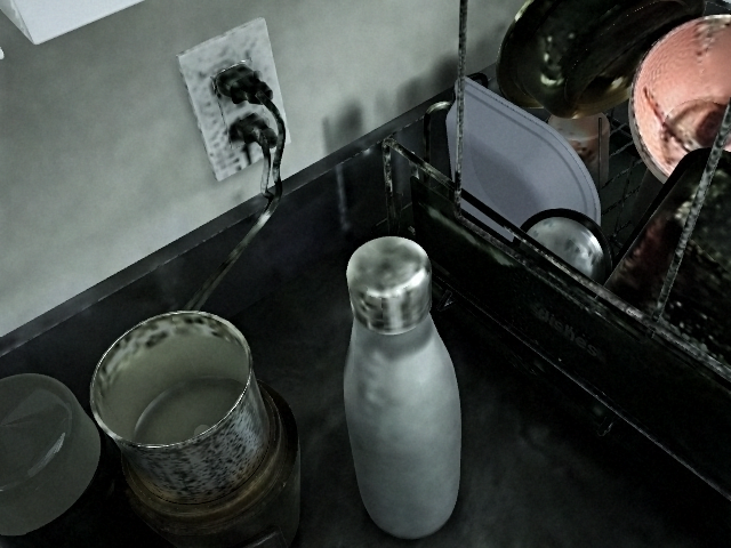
> Who's farther from the camera here, pixel [153, 275] or the black dish rack at pixel [568, 337]?
pixel [153, 275]
> Kindly provide the distance between the bottle at pixel [415, 375] and the black power cord at pixel [237, 89]. Answer in cm. Just the number.
26.4
> Depth reading at the bottle at pixel [415, 375], in cm? Just the number.
38.2
> From where this photo was taken, how far away is the black power cord at pixel [237, 89], in cm? Just the number.
52.6
> Pixel [632, 201] is it farther from camera than pixel [183, 69]? Reply YES or NO.
YES
> Can you estimate how far pixel [637, 282] is from the black dish rack at pixel [568, 337], in cm? Just the number.
8.9
